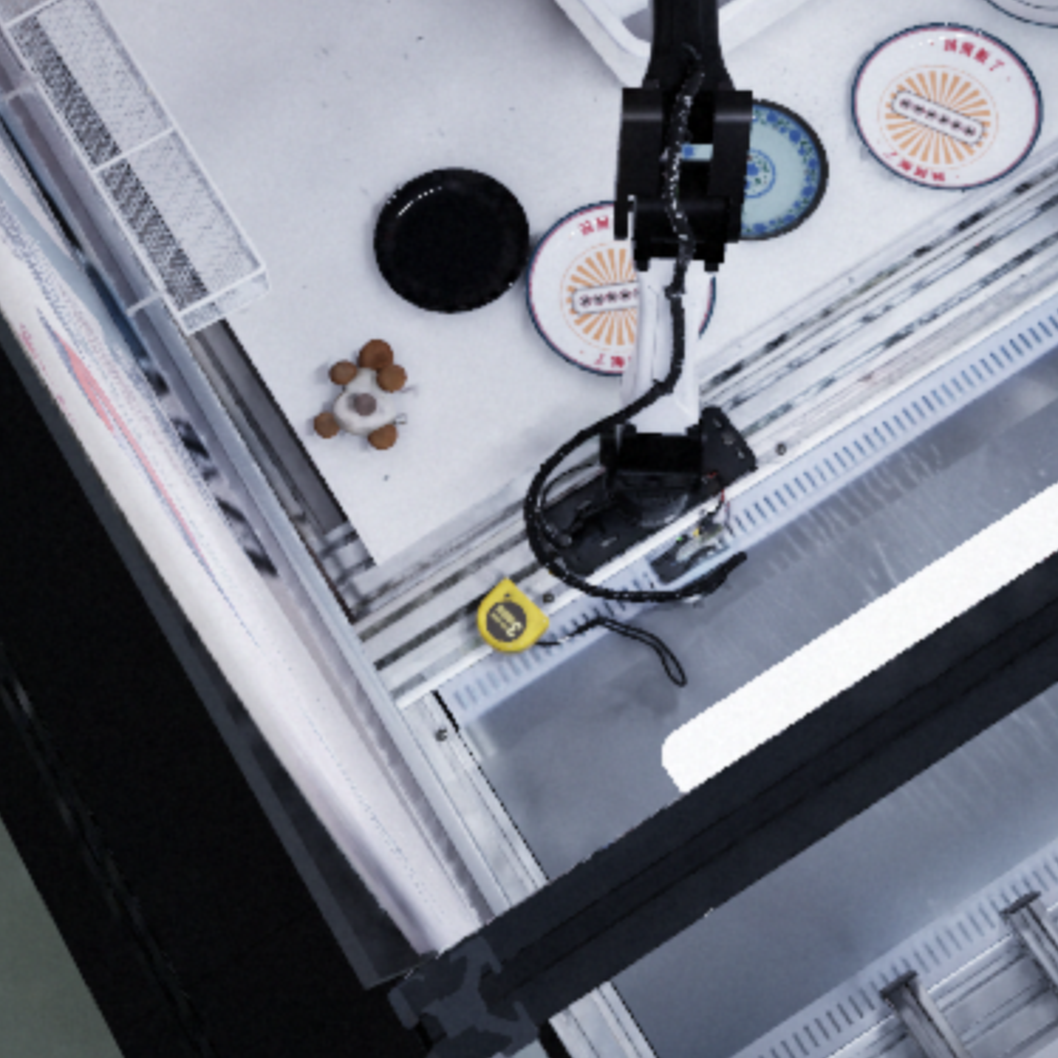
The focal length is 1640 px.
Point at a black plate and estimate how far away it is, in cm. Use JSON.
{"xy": [437, 224], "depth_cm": 160.3}
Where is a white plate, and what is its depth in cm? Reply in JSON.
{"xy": [960, 103], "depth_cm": 158.8}
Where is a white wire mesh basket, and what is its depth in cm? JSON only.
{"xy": [253, 292], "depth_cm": 125.1}
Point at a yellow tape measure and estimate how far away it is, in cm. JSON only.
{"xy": [521, 620], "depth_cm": 144.4}
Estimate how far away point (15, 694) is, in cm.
209.9
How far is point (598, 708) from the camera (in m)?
1.45
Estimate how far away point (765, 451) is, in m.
1.50
